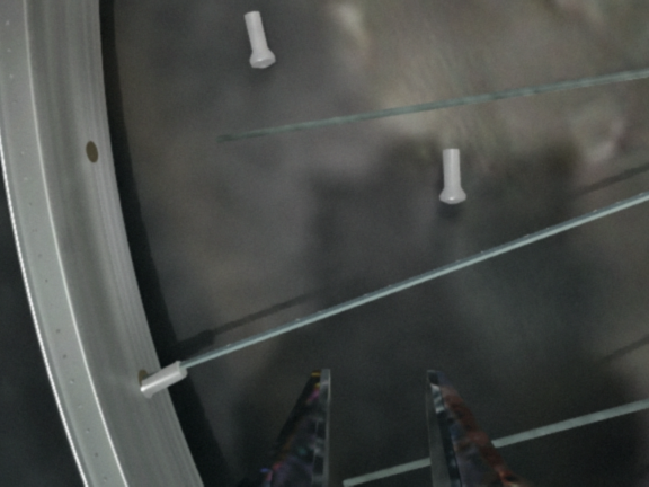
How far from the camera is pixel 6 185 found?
158 millimetres

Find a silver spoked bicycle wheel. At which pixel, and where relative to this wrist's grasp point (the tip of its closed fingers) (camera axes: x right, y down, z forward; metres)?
(60, 161), offset (-0.061, -0.038, 0.035)

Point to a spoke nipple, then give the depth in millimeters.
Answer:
(256, 34), 180 millimeters

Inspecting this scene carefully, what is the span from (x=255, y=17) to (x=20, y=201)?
6.5 cm

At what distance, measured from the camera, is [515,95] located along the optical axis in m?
0.150

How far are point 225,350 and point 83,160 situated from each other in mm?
49

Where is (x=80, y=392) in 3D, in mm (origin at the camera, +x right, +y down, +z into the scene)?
(-48, 30, 158)

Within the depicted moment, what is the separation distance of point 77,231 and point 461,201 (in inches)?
3.29

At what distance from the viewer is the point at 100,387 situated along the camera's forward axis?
15.8 cm

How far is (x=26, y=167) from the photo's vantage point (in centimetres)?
15.7

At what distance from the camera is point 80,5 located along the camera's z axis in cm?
16.9

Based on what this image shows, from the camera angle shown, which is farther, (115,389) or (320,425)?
(115,389)

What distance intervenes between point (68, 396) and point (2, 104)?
59mm

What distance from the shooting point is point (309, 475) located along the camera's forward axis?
94mm

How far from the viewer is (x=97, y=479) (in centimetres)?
15.8

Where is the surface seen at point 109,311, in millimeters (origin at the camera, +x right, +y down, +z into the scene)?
(-44, 14, 165)

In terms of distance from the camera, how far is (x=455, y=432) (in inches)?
4.07

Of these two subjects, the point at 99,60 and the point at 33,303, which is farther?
the point at 99,60

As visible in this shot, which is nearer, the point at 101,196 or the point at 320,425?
the point at 320,425
